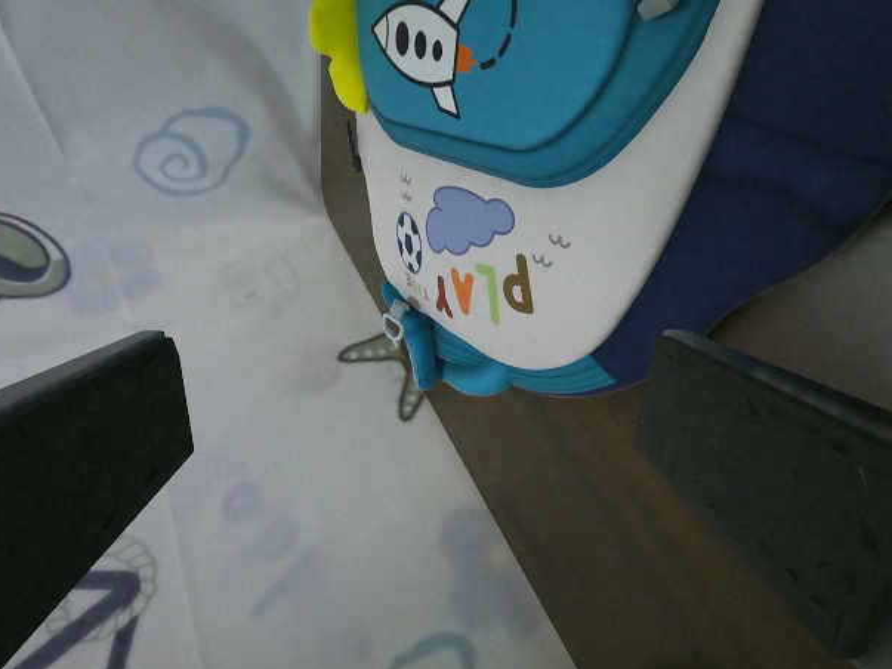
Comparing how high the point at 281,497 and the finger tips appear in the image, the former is lower.
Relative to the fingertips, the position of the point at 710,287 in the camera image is higher.
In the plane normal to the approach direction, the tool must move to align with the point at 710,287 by 10.4 cm right and 0.8 cm up.
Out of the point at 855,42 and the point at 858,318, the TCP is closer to the point at 855,42.
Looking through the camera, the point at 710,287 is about 14.8 cm away.
